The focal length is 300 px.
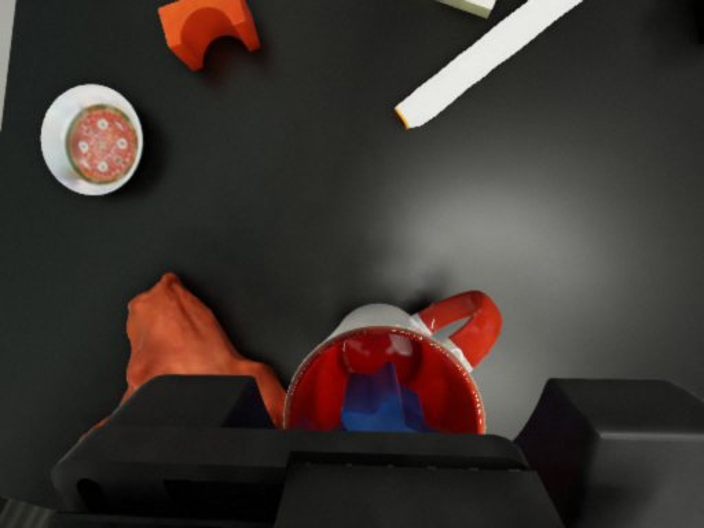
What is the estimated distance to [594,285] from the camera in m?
0.23

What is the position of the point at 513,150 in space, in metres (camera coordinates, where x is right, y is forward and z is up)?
(0.124, 0.228, 0.087)

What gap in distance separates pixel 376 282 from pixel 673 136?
0.24 meters

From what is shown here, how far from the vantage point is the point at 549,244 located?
0.23m

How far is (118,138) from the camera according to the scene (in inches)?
9.73

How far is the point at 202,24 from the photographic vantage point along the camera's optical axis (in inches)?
8.86

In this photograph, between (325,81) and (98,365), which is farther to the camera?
(98,365)

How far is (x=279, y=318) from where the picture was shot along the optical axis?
0.813ft

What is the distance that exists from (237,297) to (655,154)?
34.0 cm

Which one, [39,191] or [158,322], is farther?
[39,191]

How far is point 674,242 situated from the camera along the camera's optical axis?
0.22m

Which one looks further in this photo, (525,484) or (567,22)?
(567,22)

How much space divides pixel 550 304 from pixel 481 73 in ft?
0.60

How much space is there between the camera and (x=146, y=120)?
250mm

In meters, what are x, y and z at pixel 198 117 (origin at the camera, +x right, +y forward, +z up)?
(-0.127, 0.246, 0.121)

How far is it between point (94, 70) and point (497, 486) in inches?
14.59

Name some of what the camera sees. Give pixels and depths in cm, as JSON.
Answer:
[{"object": "orange arch block", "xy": [191, 36], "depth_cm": 22.5}, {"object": "long white strip", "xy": [466, 72], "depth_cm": 22.4}, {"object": "small dish", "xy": [88, 162], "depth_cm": 25.0}]

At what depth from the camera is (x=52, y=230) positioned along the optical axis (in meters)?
0.26
